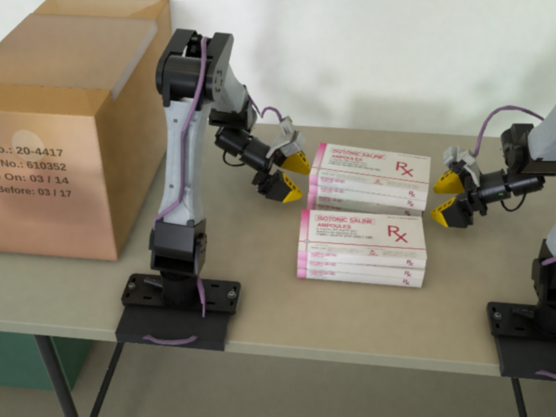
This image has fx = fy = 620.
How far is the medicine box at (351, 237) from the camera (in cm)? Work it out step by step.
Physical size ≈ 22.2 cm
Endpoints: (300, 234), (424, 242)
Apparent size = √((424 − 300)² + (242 − 234)²) = 124 px
Depth = focal length × physical size / apparent size = 620 × 22.2 / 124 = 111.0 cm
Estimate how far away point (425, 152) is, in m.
1.44
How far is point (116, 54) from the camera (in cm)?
114.2
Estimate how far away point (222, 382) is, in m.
1.81
